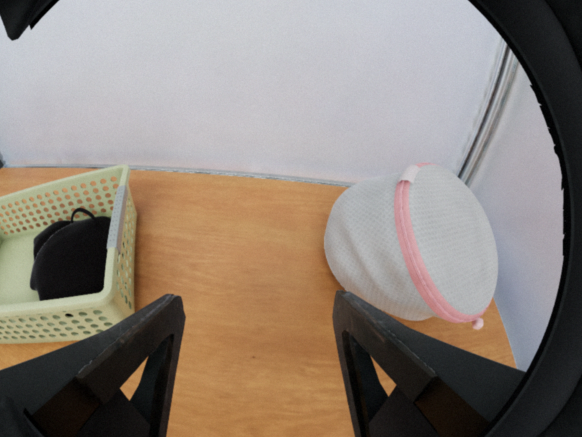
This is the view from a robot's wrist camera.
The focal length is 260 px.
- distance, fingertips to the light grey laundry bag at [375, 237]: 154 millimeters
- the light green plastic basket at [11, 296] lateral side vs the fingertips: left
- L/R of pixel [232, 73] w.r.t. gripper: left
- pixel [377, 1] lateral position vs fingertips: 160 millimeters to the right
- pixel [179, 242] sideways correction: 109 millimeters to the left
- gripper approach offset of the light green plastic basket at [11, 296]: 91 millimeters
- gripper approach offset of pixel [377, 1]: 280 millimeters
- pixel [232, 73] along-axis offset from fingertips: 341 millimeters
